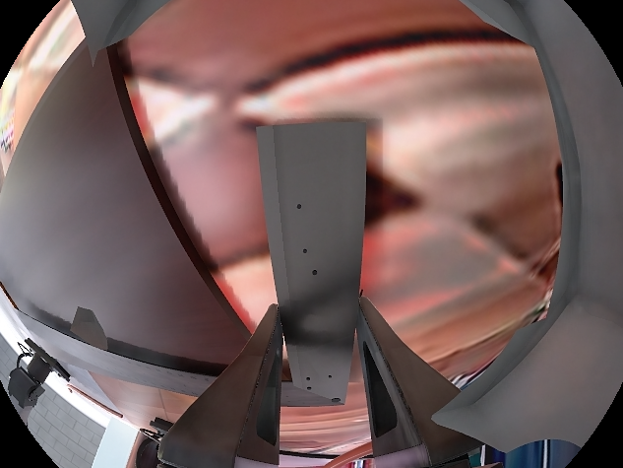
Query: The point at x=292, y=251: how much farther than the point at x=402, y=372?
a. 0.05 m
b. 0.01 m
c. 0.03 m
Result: c
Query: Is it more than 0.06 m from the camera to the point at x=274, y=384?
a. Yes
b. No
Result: a
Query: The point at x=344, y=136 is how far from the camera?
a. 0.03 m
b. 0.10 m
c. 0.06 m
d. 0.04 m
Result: c
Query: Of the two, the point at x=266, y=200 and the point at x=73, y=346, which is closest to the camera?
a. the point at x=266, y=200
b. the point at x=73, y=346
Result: a
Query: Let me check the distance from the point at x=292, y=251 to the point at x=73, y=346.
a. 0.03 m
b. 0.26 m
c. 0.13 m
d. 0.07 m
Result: b
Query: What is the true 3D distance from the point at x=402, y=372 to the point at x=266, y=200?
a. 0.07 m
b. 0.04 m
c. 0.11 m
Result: a
